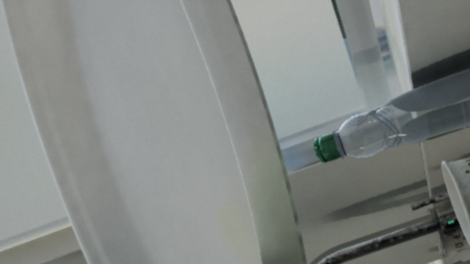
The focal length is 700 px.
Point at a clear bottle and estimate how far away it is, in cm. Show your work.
Pixel: (377, 131)
Edge pixels: (410, 90), (426, 140)
Apparent size = √((426 − 410)² + (140 − 90)²) = 52 px
Physical size ≈ 5.8 cm
Distance from the camera = focal length × physical size / apparent size = 700 × 5.8 / 52 = 78.1 cm
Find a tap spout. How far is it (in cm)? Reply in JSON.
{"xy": [377, 238], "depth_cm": 104.3}
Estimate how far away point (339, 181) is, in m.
1.001
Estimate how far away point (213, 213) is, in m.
0.138
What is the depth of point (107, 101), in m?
0.177
